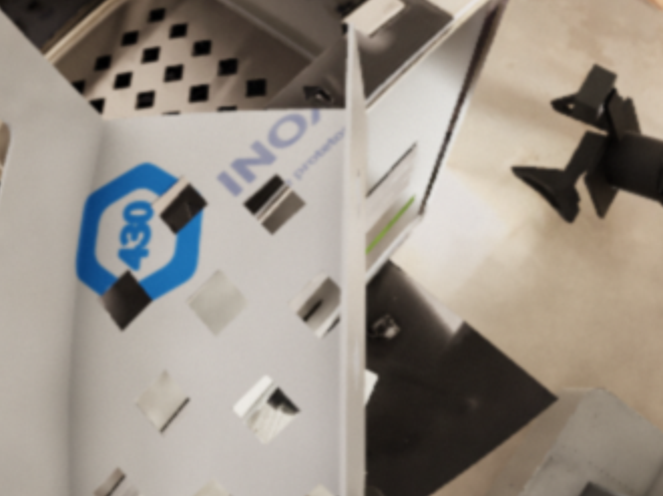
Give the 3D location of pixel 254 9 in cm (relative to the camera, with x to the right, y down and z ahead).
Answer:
(-6.0, -17.8, 35.1)

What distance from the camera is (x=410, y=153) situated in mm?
334

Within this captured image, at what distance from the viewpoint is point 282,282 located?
0.14m

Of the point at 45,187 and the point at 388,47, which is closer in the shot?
the point at 45,187

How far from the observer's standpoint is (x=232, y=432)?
0.13 metres

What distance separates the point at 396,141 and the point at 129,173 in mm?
175

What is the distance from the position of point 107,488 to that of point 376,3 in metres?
0.31

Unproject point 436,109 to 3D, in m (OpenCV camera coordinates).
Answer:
(0.066, -0.089, 0.311)

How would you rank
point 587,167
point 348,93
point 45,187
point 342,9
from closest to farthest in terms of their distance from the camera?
point 348,93
point 45,187
point 342,9
point 587,167

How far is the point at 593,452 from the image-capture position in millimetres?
933

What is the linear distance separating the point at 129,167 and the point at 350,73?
0.269 feet

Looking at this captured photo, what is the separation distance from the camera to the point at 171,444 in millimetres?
128

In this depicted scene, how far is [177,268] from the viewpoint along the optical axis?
0.463 ft

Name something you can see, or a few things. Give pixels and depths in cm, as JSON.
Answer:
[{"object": "white perforated metal panel", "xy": [25, 444], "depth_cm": 10.9}, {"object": "large perforated metal tray", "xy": [258, 51], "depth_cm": 34.6}]

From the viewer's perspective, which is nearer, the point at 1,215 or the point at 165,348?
the point at 1,215

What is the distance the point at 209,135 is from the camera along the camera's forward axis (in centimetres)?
15.2

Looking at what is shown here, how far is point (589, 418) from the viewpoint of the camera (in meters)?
0.95

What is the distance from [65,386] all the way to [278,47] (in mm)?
285
